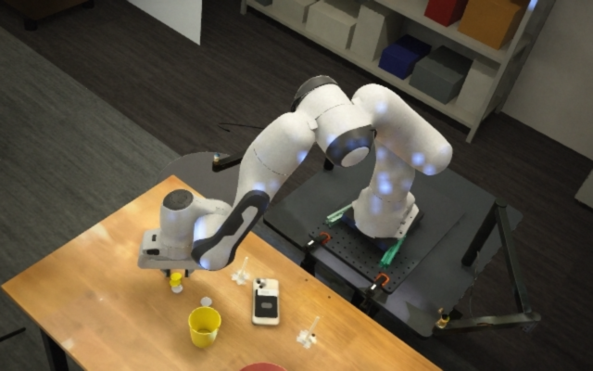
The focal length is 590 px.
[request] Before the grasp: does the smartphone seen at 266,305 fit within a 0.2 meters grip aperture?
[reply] yes
